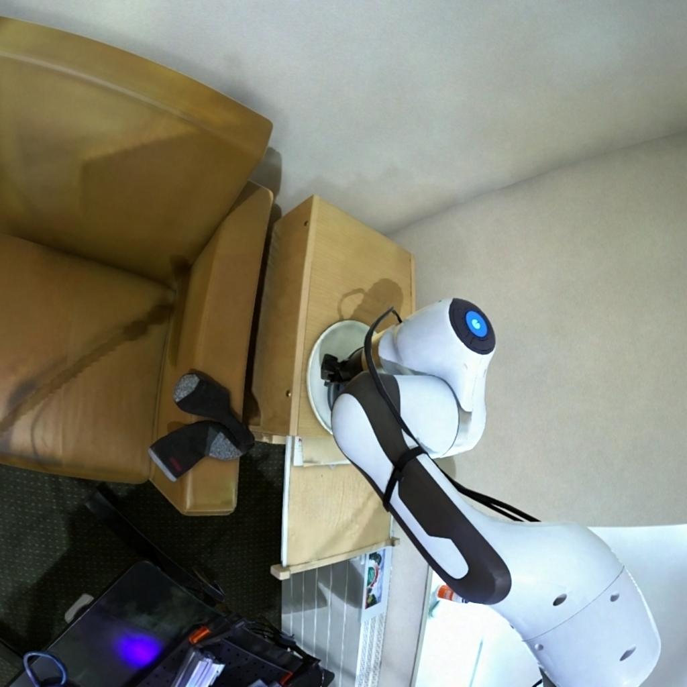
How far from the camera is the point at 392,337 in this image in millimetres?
415

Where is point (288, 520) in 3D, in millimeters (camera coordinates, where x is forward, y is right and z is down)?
(615, -112, 357)

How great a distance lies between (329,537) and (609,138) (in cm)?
124.4

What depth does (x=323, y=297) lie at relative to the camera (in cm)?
72.2

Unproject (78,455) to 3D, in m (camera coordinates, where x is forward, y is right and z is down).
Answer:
(0.558, -0.586, 0.247)

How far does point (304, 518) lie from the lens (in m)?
0.641

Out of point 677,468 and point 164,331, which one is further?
point 164,331

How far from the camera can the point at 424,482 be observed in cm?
24.5

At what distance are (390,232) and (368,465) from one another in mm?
1084

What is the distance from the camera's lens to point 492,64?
1.635ft

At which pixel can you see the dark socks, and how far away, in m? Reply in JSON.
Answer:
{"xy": [191, 449], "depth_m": 0.510}

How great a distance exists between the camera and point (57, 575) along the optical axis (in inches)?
26.26

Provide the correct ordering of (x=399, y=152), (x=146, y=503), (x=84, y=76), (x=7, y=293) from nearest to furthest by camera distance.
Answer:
(x=84, y=76) → (x=7, y=293) → (x=399, y=152) → (x=146, y=503)

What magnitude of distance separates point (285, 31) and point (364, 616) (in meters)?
1.513

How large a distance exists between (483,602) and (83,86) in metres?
0.779

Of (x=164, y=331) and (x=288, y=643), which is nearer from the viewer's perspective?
(x=288, y=643)

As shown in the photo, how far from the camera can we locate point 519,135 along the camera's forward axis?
68.5 cm

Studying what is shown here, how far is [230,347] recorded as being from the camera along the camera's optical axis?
596mm
